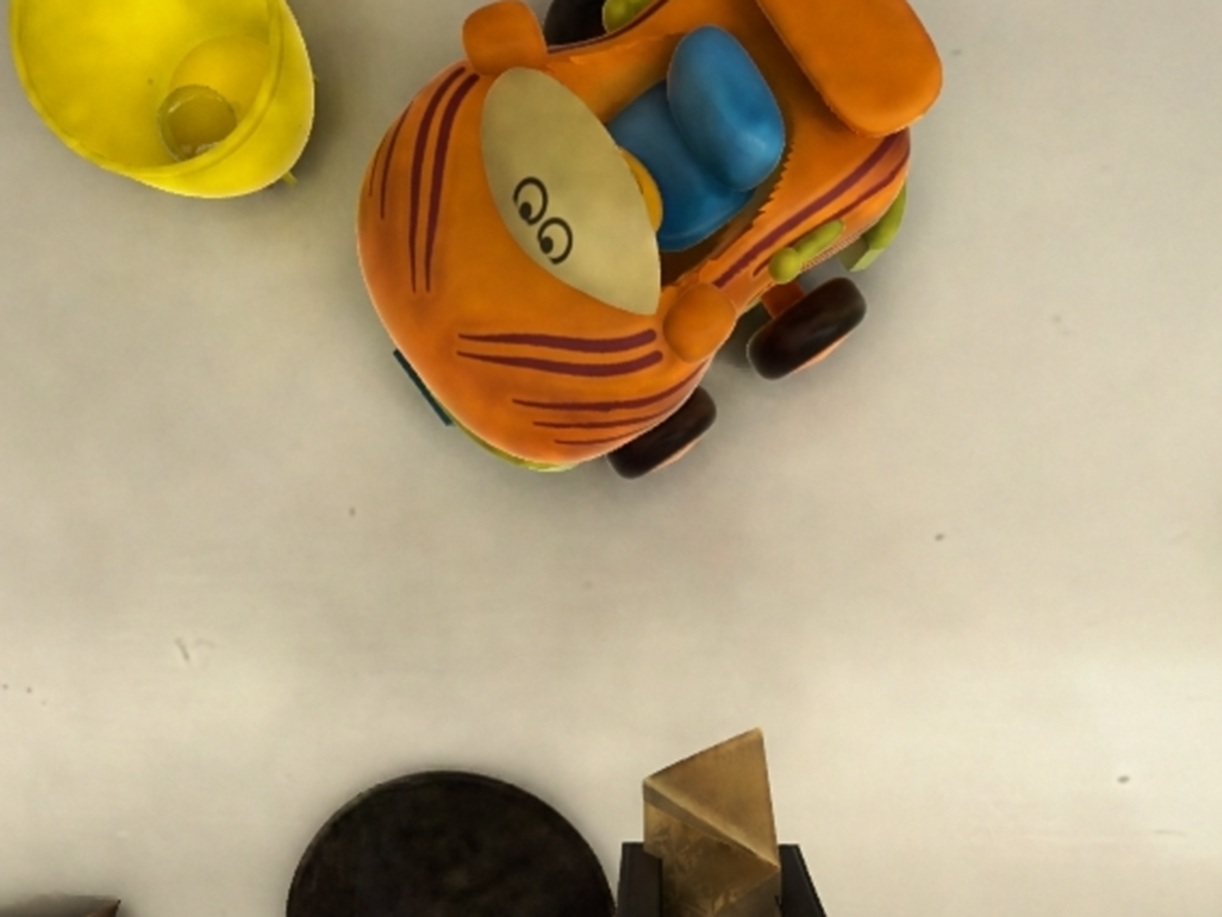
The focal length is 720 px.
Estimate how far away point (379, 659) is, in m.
0.199
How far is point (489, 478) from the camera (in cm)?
19.4
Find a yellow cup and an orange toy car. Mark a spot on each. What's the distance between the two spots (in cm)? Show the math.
Yellow cup: at (102, 16), depth ≈ 16.9 cm
Orange toy car: at (777, 85), depth ≈ 13.5 cm
Offset across the image ≈ 15.8 cm
Depth offset = 16.9 - 13.5 = 3.4 cm
Straight-line distance = √(offset across the image² + depth offset²) = √(15.8² + 3.4²) = 16.2 cm
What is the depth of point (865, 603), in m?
0.195
